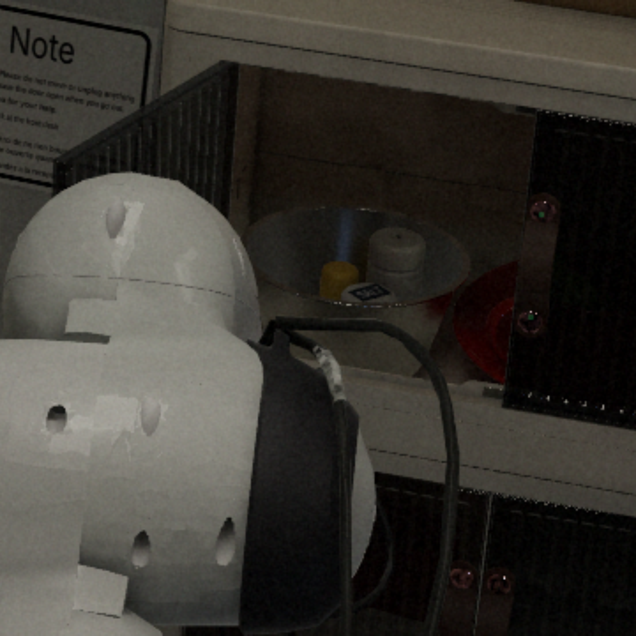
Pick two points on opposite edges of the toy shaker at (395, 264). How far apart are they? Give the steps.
Real size: about 3.7 cm
Edges: (367, 261), (423, 267)
Size in pixels = sqrt((423 - 367)^2 + (267 - 261)^2) = 56 px
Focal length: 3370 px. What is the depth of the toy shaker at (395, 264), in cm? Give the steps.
Distance from the camera = focal length * real size / size in pixels = 3370 * 3.7 / 56 = 222.7 cm
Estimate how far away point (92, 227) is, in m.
1.351
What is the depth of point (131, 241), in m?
1.347
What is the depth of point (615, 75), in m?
1.996
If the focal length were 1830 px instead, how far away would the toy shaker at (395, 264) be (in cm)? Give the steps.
Distance from the camera = focal length * real size / size in pixels = 1830 * 3.7 / 56 = 120.9 cm
